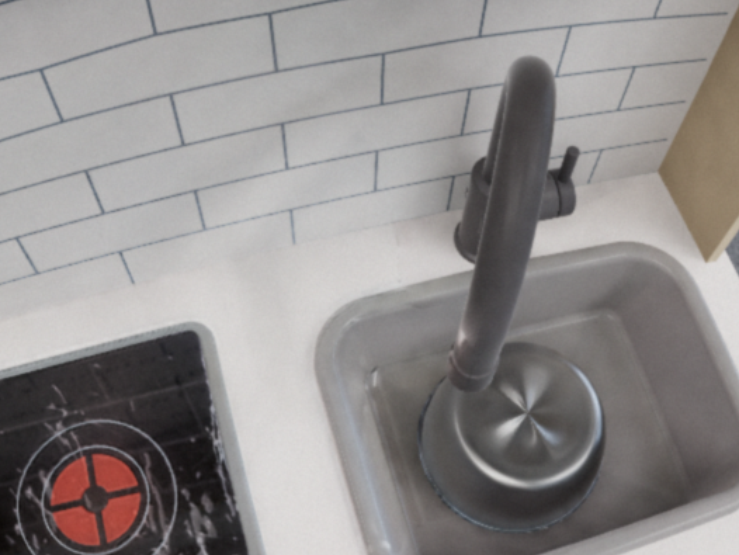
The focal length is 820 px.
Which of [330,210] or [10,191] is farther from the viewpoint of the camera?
[330,210]

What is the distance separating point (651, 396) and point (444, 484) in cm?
15.8

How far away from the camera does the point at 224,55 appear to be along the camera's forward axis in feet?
1.146

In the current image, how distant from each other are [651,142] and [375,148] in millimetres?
190

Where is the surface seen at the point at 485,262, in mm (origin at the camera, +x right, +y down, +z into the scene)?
(44, -6, 306)

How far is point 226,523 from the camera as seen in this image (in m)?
0.402

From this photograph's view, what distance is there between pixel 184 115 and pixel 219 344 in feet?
0.469

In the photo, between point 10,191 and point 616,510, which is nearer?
point 10,191

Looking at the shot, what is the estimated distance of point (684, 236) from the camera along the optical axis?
1.668 feet

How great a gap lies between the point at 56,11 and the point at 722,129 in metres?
0.364

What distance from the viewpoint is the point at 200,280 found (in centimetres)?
48.0

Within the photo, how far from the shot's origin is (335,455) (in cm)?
42.7

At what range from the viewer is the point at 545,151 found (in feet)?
0.985

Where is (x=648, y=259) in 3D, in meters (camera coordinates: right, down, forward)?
(0.175, -0.014, 0.493)

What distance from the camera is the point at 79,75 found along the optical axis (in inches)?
13.05

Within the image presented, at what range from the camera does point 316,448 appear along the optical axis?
429 mm

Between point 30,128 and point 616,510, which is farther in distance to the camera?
point 616,510

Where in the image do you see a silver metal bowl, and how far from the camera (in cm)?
(543, 451), 44.5 cm
